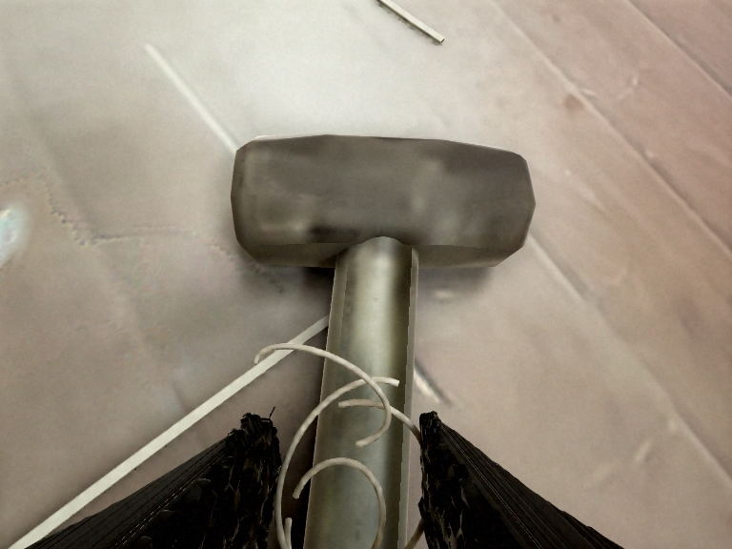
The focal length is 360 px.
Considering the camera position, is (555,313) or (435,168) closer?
(435,168)

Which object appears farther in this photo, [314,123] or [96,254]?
[314,123]

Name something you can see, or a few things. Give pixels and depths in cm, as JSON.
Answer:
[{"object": "white strip", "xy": [124, 470], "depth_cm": 11.2}, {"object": "sledgehammer", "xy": [414, 205], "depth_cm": 10.8}, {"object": "curled white strands", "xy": [282, 536], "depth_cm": 6.9}]

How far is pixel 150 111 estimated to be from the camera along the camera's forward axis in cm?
15.6

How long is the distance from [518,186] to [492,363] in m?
0.07

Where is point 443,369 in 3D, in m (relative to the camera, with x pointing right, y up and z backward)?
(0.029, -0.036, -0.134)

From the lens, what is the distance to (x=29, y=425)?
116 mm

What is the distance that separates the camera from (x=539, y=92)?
0.18 meters

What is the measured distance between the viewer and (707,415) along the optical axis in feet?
0.45

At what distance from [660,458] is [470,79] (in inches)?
7.13

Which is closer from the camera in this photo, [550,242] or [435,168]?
[435,168]

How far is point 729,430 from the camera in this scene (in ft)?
0.45

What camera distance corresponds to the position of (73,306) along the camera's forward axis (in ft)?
0.42

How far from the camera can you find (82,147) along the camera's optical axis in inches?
5.80

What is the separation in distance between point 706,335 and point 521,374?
8.4 centimetres

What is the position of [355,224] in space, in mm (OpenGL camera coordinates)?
(-3, 15, -108)

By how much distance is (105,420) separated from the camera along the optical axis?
0.388 feet

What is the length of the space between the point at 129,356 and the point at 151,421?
24 mm
